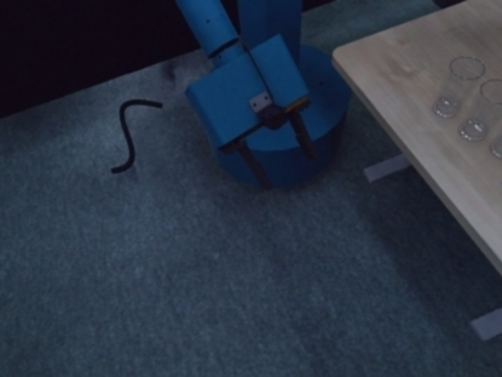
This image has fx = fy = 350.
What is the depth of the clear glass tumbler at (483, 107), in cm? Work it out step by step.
Actual span ≈ 6.2 cm
Edge pixels: (472, 99), (499, 120)
Span in pixels = √((499 − 472)² + (120 − 99)²) = 34 px
Distance from the camera = focal length × actual span ÷ span in pixels = 350 × 6.2 ÷ 34 = 63.8 cm
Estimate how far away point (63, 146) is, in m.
1.67
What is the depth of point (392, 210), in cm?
133.6
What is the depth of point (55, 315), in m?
1.28
